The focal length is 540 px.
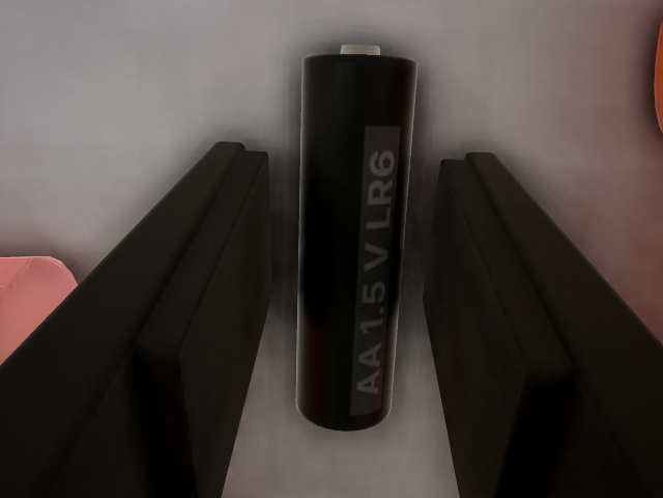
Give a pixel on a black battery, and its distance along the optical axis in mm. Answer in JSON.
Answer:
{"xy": [337, 295], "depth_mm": 67}

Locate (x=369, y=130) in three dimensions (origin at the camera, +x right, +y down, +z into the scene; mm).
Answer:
(4, -14, 61)

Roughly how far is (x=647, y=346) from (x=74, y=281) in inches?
2.96

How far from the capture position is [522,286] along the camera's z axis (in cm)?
4.2

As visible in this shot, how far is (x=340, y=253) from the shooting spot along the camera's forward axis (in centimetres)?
6.6

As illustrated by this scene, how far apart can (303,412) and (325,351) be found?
11 millimetres

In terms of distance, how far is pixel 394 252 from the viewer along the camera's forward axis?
0.222 ft

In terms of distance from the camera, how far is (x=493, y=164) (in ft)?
0.213

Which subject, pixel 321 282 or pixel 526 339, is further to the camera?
pixel 321 282

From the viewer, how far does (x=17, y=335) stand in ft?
0.217

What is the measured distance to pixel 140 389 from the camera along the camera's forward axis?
1.42 inches

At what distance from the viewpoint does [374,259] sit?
0.217ft

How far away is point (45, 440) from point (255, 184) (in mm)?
38

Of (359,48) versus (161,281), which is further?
(359,48)

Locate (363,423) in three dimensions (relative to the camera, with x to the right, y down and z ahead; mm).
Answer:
(4, 24, 73)

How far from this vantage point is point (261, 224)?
0.219 ft

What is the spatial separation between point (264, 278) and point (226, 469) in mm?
26
